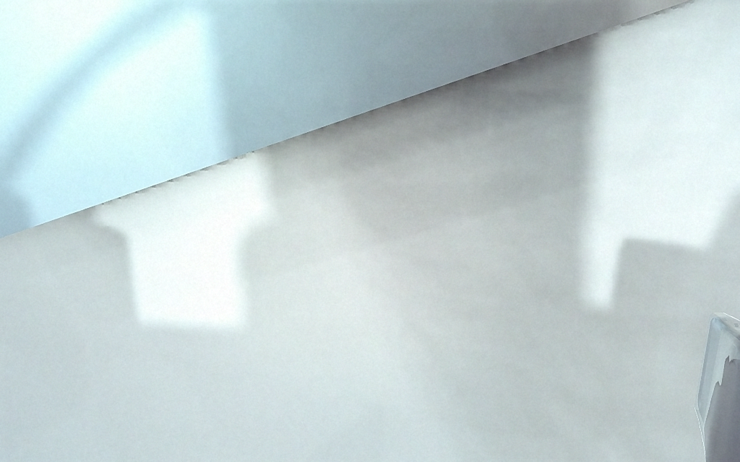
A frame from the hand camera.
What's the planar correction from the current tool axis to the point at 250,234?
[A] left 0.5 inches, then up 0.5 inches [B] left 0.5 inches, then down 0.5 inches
B

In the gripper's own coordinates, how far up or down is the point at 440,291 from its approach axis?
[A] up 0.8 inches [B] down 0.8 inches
B

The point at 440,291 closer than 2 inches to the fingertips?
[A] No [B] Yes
A

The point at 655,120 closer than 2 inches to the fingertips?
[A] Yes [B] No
B

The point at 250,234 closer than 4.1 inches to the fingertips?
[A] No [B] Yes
B

